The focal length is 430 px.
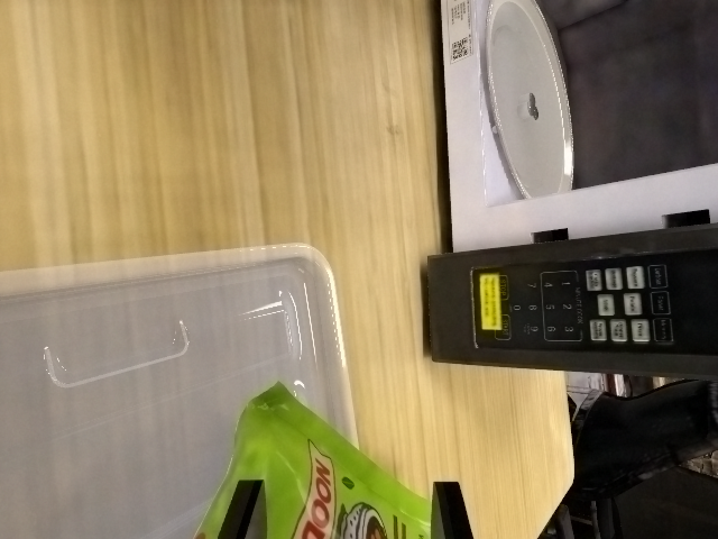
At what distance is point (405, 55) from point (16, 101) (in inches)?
11.60

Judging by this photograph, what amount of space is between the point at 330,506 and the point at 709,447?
53.01 inches

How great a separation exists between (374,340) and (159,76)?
20.5cm

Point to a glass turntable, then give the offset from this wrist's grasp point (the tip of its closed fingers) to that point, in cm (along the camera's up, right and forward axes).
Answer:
(527, 133), offset (21.6, 18.0, 31.6)

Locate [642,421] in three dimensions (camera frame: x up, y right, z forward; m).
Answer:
(-0.473, 0.881, 1.352)

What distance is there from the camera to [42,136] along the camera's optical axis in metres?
0.168

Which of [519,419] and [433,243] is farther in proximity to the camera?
[519,419]

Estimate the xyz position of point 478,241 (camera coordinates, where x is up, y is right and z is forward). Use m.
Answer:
(0.022, 0.097, 0.353)

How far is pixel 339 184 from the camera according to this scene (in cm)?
29.5

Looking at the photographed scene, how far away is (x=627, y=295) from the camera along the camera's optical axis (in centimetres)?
25.7

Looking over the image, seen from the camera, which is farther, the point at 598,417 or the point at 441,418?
the point at 598,417

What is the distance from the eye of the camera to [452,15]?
379 millimetres

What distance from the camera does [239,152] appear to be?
236 millimetres

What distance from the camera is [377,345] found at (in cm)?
31.2

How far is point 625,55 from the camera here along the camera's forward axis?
53.3cm

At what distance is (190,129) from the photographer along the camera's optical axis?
21.5 centimetres

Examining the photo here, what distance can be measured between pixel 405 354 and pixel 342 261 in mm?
97

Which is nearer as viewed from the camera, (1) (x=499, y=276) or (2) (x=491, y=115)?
(1) (x=499, y=276)
